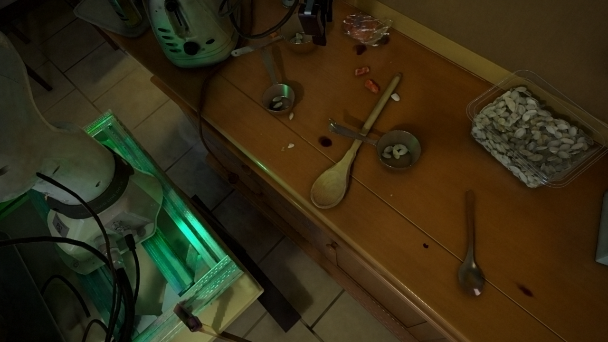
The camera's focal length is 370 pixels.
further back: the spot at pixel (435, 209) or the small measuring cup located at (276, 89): The small measuring cup located at (276, 89)
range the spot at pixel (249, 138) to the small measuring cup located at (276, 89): 11 centimeters
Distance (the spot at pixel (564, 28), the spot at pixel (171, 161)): 154 centimeters
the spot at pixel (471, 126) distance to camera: 64 centimeters
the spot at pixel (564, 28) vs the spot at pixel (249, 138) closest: The spot at pixel (564, 28)
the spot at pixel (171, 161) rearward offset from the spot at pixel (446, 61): 100 centimeters
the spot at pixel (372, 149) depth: 64 centimeters
